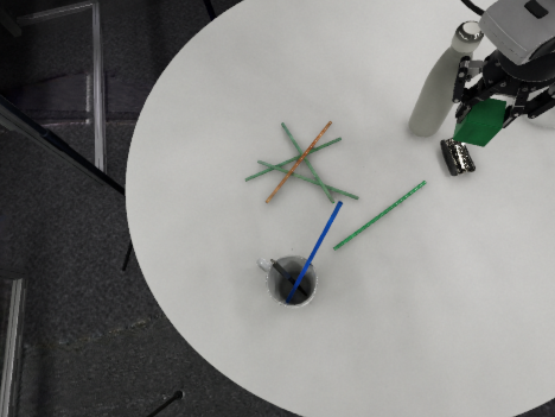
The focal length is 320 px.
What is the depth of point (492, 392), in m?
0.56
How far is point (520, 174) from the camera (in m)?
0.68
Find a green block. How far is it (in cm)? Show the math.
Position in the image: (482, 117)
Edge pixels: (465, 117), (502, 125)
Span in the image = √((502 − 465)² + (125 − 117)²) = 38 px
True span ≈ 5.2 cm
Depth = focal length × true span ÷ span in the image = 320 × 5.2 ÷ 38 = 43.8 cm
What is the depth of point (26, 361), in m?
1.42
